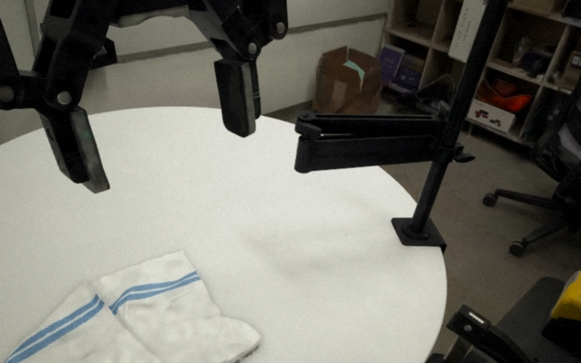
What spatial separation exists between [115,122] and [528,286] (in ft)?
5.366

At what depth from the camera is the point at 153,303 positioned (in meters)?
0.670

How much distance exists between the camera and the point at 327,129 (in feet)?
2.317

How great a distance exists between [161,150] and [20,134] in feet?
3.330

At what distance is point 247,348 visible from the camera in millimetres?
629

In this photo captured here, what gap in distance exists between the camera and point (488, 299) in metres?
1.789

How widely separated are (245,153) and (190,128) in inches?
6.46

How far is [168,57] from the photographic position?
2042mm

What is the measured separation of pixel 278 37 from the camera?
23.4 centimetres

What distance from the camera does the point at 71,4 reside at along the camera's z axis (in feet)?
0.627

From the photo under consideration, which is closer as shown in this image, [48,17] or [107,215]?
[48,17]

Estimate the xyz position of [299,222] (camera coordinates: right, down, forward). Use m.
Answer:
(0.016, 0.076, 0.883)

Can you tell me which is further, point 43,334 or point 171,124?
point 171,124

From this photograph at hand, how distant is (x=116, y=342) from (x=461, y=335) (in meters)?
0.413

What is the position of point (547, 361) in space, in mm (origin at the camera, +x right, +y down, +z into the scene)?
(262, 183, 489)

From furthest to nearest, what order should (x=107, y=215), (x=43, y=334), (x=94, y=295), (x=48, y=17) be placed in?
(x=107, y=215) → (x=94, y=295) → (x=43, y=334) → (x=48, y=17)

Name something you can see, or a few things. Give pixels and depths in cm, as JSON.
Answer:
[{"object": "black stand", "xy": [495, 9], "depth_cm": 66.3}, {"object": "desk chair", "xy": [568, 188], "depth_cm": 184.6}]

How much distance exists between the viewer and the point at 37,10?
5.220 ft
